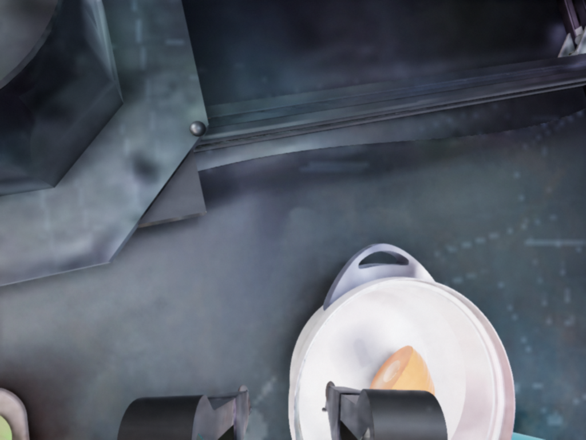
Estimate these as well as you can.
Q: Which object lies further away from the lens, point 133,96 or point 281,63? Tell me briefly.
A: Between point 133,96 and point 281,63, the more distant from the lens is point 281,63.
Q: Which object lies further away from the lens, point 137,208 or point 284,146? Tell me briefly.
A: Between point 137,208 and point 284,146, the more distant from the lens is point 284,146.
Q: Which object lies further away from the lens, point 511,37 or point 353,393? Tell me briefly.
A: Between point 511,37 and point 353,393, the more distant from the lens is point 511,37.
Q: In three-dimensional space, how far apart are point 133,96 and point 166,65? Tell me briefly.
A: In the real scene, point 133,96 and point 166,65 are separated by 1 inch, point to point.
